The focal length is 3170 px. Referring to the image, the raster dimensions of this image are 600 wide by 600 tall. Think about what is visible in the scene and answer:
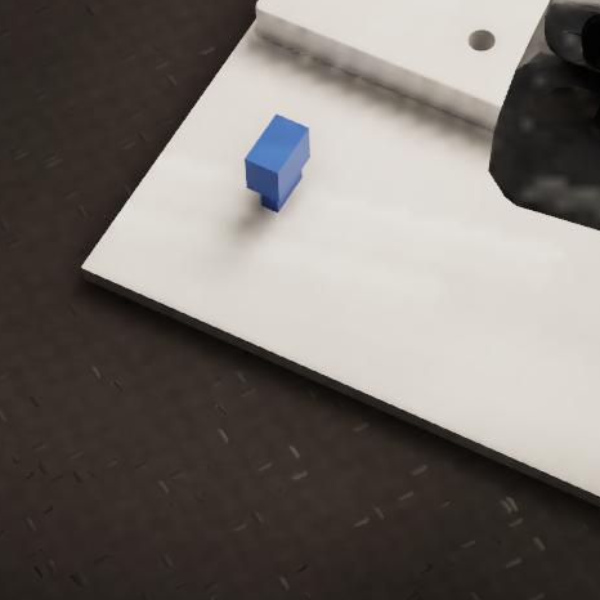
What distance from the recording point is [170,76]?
1082 mm

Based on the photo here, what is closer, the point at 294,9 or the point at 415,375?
the point at 415,375

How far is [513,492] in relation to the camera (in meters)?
0.98

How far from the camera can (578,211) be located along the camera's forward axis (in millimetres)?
914

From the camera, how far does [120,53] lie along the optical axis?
3.570 feet

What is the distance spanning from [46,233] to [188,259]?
0.166 ft

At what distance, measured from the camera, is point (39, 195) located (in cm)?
105.5

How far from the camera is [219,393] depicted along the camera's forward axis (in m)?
1.01

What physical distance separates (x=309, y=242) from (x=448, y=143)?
61 millimetres

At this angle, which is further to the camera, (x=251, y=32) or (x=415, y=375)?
(x=251, y=32)

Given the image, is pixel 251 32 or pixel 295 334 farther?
pixel 251 32

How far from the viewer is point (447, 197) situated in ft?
3.42

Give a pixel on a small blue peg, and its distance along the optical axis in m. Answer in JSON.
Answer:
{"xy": [276, 161], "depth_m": 1.019}

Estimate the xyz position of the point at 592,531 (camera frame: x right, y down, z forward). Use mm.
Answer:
(90, 71, 976)

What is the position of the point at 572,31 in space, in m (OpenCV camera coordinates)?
(0.073, -0.072, 0.848)

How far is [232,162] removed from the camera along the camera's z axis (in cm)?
105.2

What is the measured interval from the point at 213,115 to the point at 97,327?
89 mm

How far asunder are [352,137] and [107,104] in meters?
0.09
